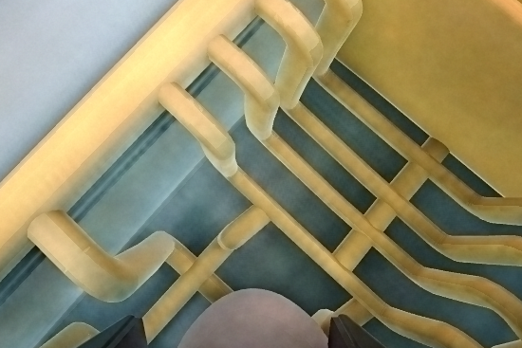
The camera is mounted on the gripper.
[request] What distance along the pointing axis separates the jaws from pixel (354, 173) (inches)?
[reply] 0.9
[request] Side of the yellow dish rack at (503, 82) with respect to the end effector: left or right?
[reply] right
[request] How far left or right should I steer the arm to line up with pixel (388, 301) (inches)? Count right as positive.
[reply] +1.3
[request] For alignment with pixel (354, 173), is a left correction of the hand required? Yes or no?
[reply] no
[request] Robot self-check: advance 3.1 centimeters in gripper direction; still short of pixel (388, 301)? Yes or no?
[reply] no
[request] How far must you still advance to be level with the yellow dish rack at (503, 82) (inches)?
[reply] 0.5
